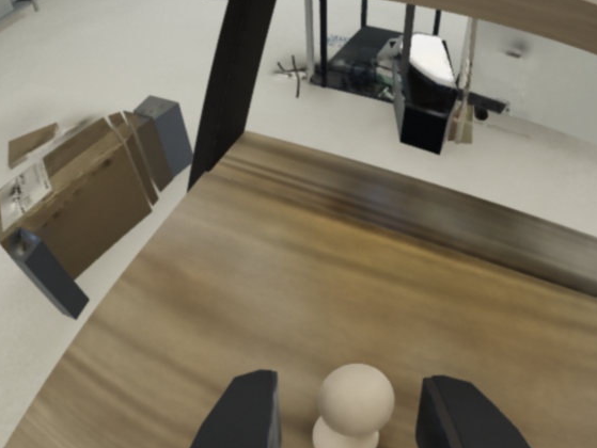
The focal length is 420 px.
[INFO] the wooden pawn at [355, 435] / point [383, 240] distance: 11.8cm
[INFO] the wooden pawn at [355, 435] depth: 9.6cm
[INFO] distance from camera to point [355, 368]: 10.2cm
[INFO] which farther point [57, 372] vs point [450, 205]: point [450, 205]
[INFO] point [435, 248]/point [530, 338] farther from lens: point [435, 248]
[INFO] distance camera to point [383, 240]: 20.2cm
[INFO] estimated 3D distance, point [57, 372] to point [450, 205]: 21.5cm
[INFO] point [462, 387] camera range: 9.5cm
